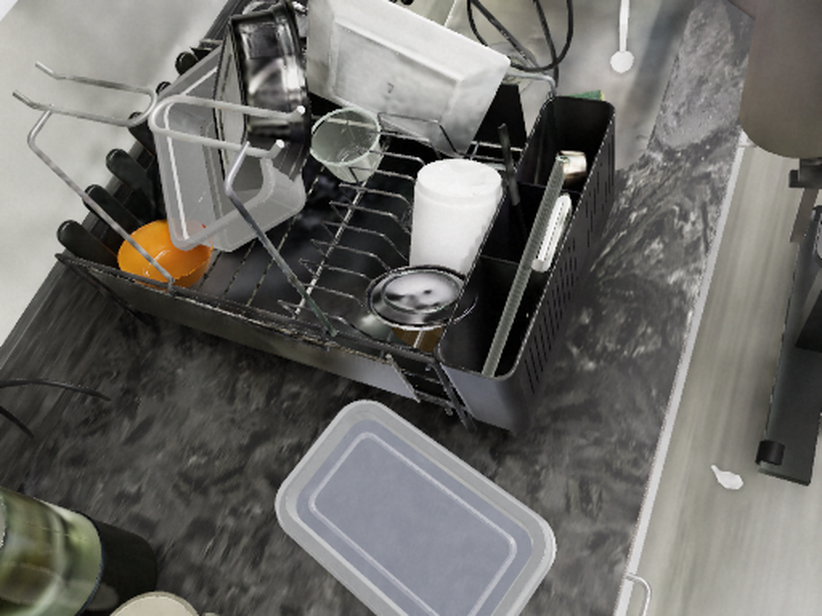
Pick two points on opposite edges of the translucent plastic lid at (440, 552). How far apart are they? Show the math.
Physical size: about 23.3 cm
Opposite edges: (304, 455), (521, 610)
Apparent size = sqrt((521 - 304)^2 + (610 - 455)^2) = 267 px
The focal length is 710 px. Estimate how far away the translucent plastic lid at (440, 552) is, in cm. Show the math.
Depth = focal length * physical size / apparent size = 710 * 23.3 / 267 = 62.0 cm
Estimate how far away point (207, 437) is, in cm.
71.5
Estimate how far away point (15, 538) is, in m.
0.500
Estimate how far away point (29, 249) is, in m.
0.712
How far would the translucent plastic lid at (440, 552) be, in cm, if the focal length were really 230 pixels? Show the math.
Depth = focal length * physical size / apparent size = 230 * 23.3 / 267 = 20.1 cm
